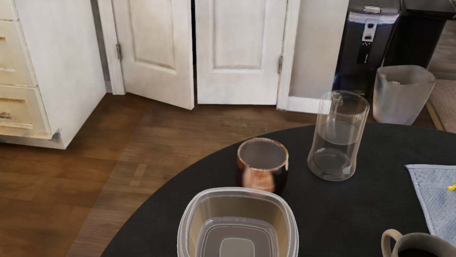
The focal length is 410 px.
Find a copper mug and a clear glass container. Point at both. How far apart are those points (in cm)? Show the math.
Copper mug: at (258, 160), depth ≈ 75.9 cm
Clear glass container: at (344, 109), depth ≈ 78.2 cm
Difference in the image plane ≈ 19.0 cm
Depth difference = 78.2 − 75.9 = 2.3 cm
Distance = √(difference in the image plane² + depth difference²) = √(19.0² + 2.3²) = 19.1 cm
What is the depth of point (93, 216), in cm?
166.6
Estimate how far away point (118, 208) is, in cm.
170.4
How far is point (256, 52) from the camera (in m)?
2.14
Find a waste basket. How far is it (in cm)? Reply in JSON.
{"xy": [391, 88], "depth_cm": 204.3}
